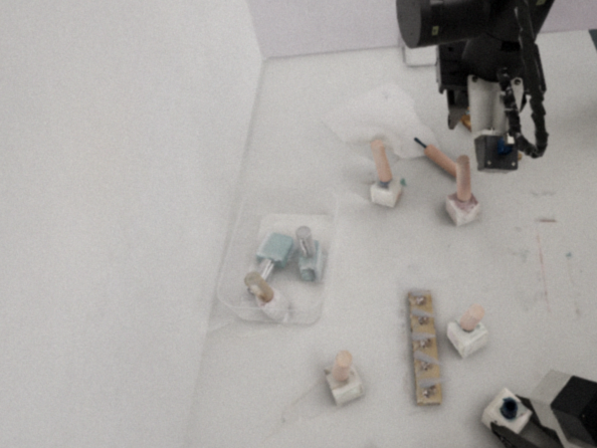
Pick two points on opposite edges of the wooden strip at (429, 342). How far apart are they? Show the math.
True size: about 10.7 cm
Endpoints: (424, 289), (435, 405)
Size in pixels = sqrt((435 - 424)^2 + (405 - 289)^2) = 117 px
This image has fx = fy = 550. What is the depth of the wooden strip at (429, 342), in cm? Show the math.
Distance from the camera = focal length * true size / size in pixels = 550 * 10.7 / 117 = 50.3 cm
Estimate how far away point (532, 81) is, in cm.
35.5
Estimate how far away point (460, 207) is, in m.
0.60
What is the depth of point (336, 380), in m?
0.49
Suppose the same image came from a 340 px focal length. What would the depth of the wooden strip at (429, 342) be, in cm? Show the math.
Distance from the camera = focal length * true size / size in pixels = 340 * 10.7 / 117 = 31.1 cm
